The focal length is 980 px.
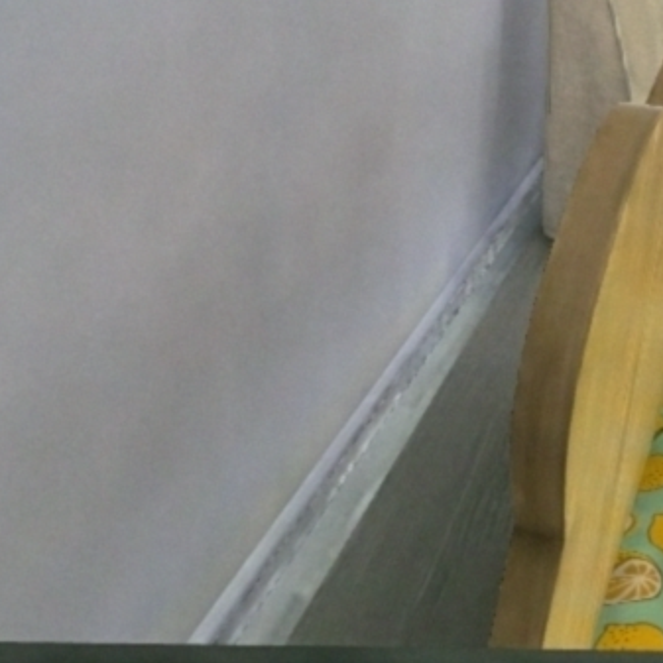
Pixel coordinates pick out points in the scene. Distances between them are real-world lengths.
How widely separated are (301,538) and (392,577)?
0.067m

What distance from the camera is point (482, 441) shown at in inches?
20.81

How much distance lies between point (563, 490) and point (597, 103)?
0.553 m

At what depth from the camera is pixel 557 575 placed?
17.8 cm

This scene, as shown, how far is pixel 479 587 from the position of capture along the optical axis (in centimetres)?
43.9

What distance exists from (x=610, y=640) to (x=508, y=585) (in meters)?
0.107

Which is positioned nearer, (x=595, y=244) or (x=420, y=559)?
(x=595, y=244)

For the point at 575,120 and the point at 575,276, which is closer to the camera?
the point at 575,276

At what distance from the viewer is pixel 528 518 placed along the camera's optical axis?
176mm

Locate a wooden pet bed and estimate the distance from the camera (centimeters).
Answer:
(612,284), 16.6 centimeters

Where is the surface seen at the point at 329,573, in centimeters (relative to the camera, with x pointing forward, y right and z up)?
(44.8, 0.0, -10.6)

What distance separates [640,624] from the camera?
0.273 metres

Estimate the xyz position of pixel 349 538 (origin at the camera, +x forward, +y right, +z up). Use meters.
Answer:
(0.467, 0.009, -0.095)

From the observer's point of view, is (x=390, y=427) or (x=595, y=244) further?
(x=390, y=427)

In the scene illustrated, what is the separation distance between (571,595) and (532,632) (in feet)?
0.094

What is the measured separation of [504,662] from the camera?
0.98 inches

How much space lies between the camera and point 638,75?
65.1 centimetres

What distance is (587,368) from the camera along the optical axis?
0.520 ft
